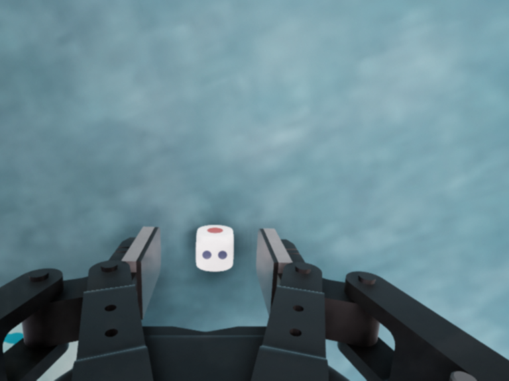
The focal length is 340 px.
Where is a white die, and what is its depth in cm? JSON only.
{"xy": [215, 258], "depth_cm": 15.3}
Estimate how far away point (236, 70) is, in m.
0.152
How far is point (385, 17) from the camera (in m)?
0.150
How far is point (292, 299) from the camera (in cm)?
8.2
